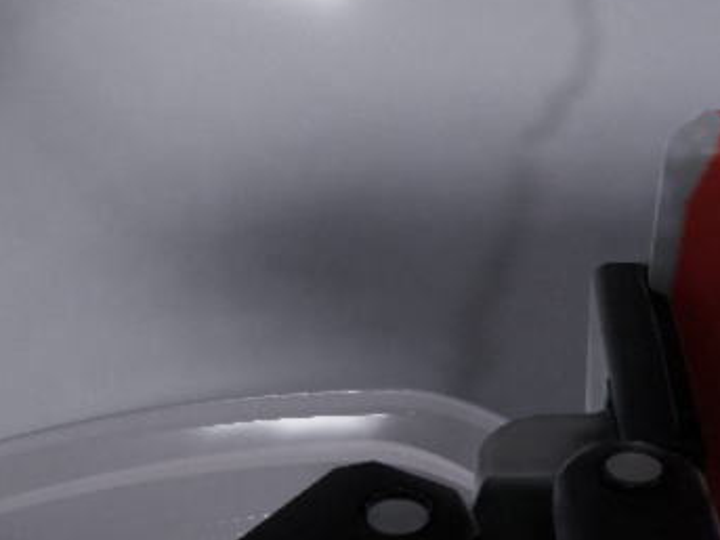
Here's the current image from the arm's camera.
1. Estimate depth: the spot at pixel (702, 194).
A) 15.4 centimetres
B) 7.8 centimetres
A) 15.4 centimetres
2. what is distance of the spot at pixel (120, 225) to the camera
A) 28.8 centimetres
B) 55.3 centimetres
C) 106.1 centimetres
A) 28.8 centimetres
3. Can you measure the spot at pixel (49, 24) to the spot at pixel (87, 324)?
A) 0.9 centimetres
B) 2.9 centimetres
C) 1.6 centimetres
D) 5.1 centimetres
D) 5.1 centimetres
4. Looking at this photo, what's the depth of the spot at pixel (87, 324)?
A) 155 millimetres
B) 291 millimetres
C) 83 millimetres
B) 291 millimetres
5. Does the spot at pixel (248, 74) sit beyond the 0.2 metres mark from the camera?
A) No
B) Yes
B) Yes
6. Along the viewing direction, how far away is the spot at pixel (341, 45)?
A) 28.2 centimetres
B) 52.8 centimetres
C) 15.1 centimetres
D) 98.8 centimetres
A) 28.2 centimetres
